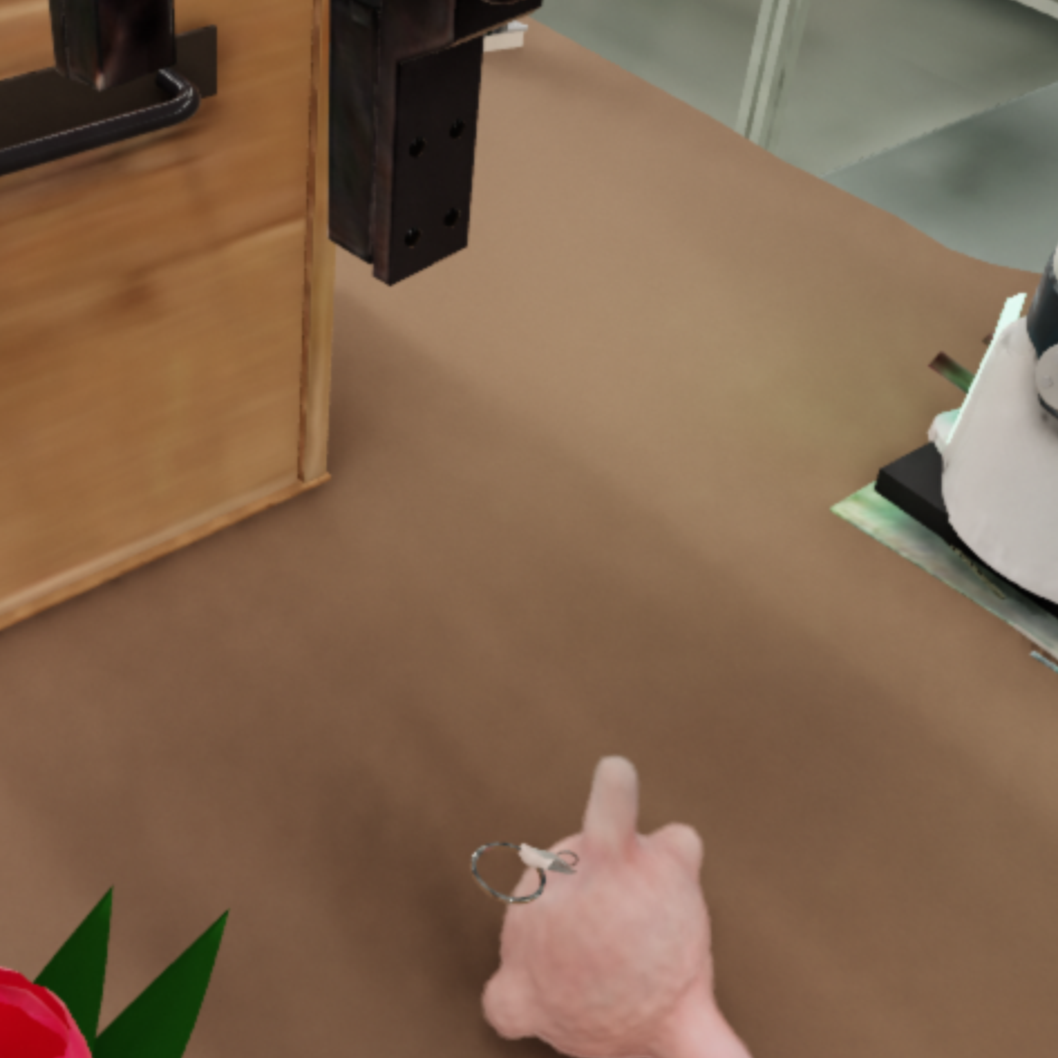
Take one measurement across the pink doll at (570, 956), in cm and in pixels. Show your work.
Actual size ≈ 7.9 cm
Endpoints: (489, 976), (710, 922)
Size in the image = √((710 − 489)² + (976 − 922)²) = 228 px
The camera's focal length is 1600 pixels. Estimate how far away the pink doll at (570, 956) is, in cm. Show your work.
Distance from the camera = focal length × actual size / size in the image = 1600 × 7.9 / 228 = 55.4 cm
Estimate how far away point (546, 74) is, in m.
1.24
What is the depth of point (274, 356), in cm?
76.0
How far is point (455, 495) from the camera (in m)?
0.83
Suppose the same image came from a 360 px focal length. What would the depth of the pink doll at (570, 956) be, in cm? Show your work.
Distance from the camera = focal length × actual size / size in the image = 360 × 7.9 / 228 = 12.5 cm
